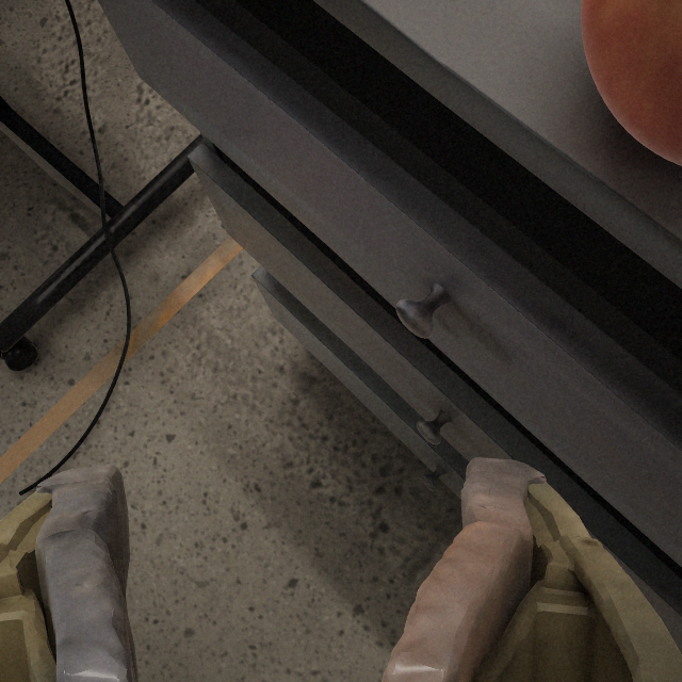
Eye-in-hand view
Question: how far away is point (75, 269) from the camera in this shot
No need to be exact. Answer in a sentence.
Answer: Point (75, 269) lies at roughly 115 centimeters from the camera.

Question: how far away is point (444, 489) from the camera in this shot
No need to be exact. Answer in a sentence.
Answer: Point (444, 489) lies at roughly 107 centimeters from the camera.

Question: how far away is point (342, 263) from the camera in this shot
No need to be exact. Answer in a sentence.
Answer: Point (342, 263) lies at roughly 64 centimeters from the camera.

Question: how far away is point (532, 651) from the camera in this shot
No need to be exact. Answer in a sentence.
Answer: Point (532, 651) lies at roughly 11 centimeters from the camera.

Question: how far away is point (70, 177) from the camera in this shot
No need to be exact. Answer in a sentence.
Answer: Point (70, 177) lies at roughly 120 centimeters from the camera.

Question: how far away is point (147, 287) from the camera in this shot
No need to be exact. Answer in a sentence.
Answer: Point (147, 287) lies at roughly 122 centimeters from the camera.

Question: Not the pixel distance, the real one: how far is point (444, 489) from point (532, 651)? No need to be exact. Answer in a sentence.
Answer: The distance of point (444, 489) from point (532, 651) is about 97 centimeters.

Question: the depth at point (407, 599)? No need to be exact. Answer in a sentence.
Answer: Point (407, 599) sits 103 centimeters from the camera.

